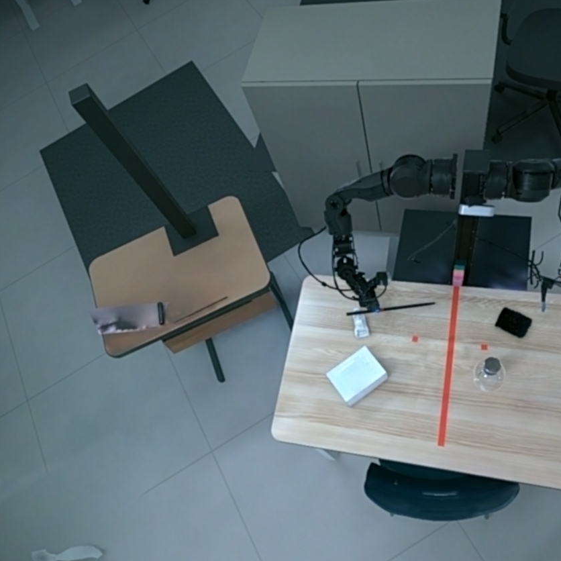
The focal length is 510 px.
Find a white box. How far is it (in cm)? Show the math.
Position in the image: (351, 380)
Opposite edges: (337, 390), (377, 361)
Apparent size = sqrt((377 - 337)**2 + (390 - 361)**2) = 49 px
Actual size ~ 15.3 cm
Distance from the camera = focal length * actual size / apparent size = 510 * 15.3 / 49 = 159.2 cm
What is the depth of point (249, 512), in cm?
226.4
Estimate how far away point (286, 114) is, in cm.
199.3
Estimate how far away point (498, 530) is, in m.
2.030
